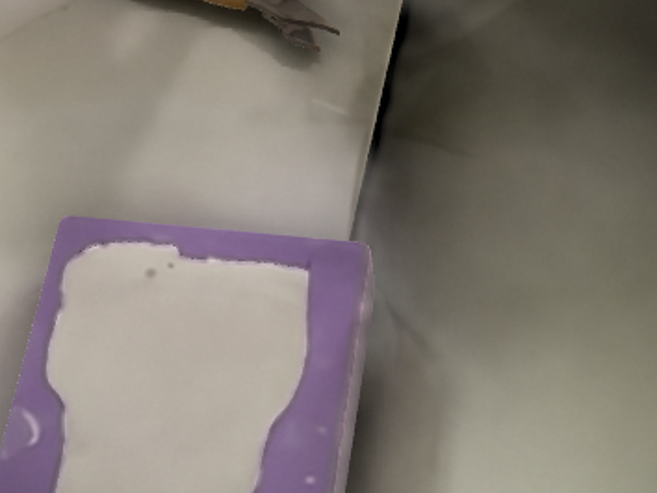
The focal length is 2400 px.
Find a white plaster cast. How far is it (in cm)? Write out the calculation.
Pixel: (210, 391)
Edges: (50, 382), (298, 382)
Apparent span = 298 - 50 = 248 px
Actual span ≈ 5.5 cm
Depth = focal length * actual span / apparent span = 2400 * 5.5 / 248 = 53.2 cm
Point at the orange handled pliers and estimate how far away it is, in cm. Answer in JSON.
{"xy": [290, 10], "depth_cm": 61.8}
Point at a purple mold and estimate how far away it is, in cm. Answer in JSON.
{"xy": [310, 436], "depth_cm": 51.9}
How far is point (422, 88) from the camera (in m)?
0.606
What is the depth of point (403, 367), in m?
0.553
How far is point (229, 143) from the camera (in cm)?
60.0
